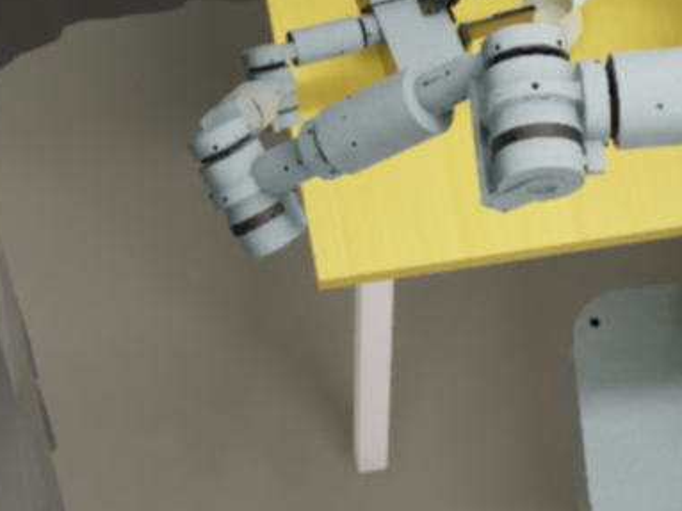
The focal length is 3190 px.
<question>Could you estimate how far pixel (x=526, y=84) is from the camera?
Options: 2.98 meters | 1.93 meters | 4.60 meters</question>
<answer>2.98 meters</answer>
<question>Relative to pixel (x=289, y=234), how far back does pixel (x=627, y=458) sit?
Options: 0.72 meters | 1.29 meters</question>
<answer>0.72 meters</answer>
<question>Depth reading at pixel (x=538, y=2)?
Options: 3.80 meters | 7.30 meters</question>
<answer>3.80 meters</answer>
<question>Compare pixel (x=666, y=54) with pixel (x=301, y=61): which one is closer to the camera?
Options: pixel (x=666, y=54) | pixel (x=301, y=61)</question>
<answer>pixel (x=666, y=54)</answer>
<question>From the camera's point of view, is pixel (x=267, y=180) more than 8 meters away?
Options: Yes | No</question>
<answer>No</answer>
